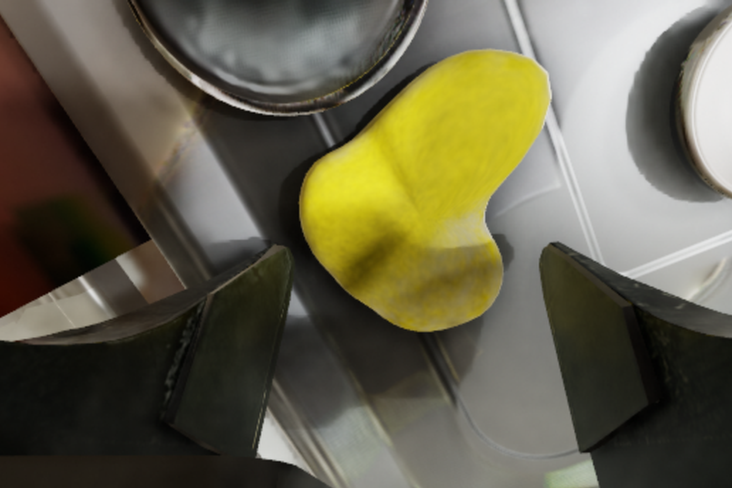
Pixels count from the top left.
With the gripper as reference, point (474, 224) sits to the right.
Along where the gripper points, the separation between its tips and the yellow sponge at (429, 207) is 1.0 centimetres.
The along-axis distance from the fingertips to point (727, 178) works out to 1.6 centimetres.
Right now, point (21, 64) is 15.0 centimetres from the gripper tips.
